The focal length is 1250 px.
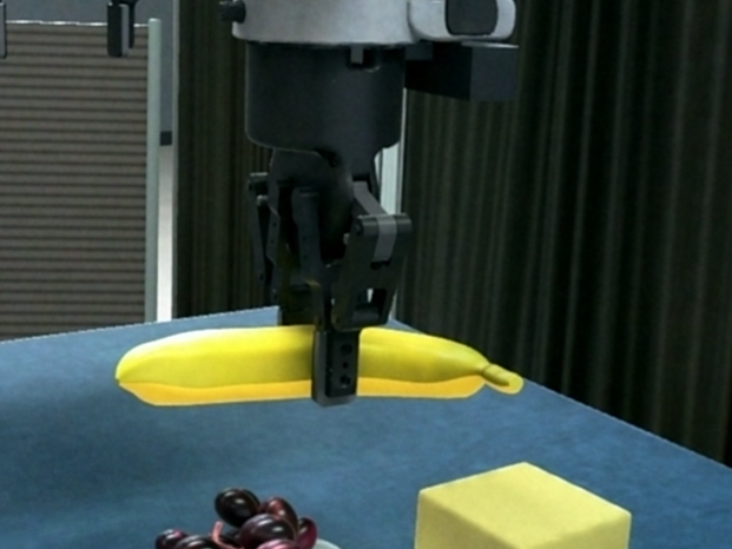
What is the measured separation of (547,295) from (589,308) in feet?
0.16

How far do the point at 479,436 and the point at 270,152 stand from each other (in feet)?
2.19

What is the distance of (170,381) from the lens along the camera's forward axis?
556 mm

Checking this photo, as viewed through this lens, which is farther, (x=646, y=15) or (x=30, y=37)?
(x=30, y=37)

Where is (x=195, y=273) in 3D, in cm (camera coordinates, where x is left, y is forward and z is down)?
(23.3, 169.8, -0.1)

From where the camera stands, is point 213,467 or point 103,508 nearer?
point 103,508

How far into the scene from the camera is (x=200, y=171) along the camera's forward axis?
1648 mm

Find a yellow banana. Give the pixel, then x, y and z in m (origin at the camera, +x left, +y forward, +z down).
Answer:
(228, 356), at (0.064, 0.575, 0.038)

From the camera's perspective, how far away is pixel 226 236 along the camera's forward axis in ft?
5.18

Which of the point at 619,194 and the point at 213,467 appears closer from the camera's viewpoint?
the point at 213,467

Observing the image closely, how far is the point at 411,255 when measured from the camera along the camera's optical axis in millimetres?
1213

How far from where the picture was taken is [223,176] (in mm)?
1575

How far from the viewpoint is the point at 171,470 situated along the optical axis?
0.76m

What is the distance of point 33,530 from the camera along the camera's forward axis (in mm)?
675

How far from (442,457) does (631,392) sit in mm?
259

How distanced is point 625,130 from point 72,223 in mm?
984

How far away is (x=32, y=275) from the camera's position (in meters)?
1.74

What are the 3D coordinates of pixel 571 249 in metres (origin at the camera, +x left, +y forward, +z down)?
(-0.169, 1.042, -0.021)
